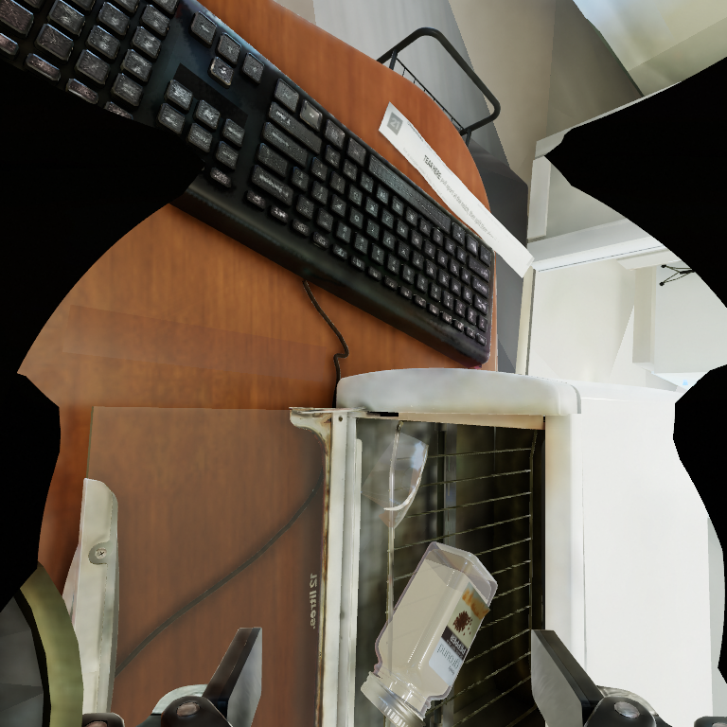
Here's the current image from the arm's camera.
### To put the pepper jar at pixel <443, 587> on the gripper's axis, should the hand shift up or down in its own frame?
down

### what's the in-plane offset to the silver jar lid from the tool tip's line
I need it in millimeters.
13 right; 108 down

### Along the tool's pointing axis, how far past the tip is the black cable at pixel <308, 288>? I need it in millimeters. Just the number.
204

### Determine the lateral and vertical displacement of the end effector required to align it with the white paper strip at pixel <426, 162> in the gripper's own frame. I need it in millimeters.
52 right; 303 up

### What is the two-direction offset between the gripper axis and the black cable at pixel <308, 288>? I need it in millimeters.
52 left; 160 up

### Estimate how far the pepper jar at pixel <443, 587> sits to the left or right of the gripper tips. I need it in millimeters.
44 right

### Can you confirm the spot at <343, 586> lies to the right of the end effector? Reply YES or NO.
NO

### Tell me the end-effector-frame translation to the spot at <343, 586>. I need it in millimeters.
25 left; 63 down; 197 forward

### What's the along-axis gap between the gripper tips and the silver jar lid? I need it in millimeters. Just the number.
126

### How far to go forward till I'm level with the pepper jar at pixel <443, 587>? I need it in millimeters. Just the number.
162

